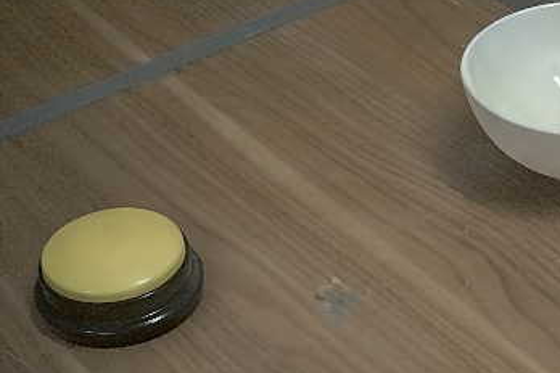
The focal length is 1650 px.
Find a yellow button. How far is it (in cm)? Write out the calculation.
Location: (121, 258)
Opposite edges: (37, 278), (204, 278)
Span in pixels = 204 - 37 = 167 px
Actual span: about 8.4 cm
Depth = focal length * actual span / span in pixels = 1650 * 8.4 / 167 = 83.0 cm
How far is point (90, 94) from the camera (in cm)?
102.7
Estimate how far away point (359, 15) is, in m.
1.10
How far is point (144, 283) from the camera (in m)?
0.83
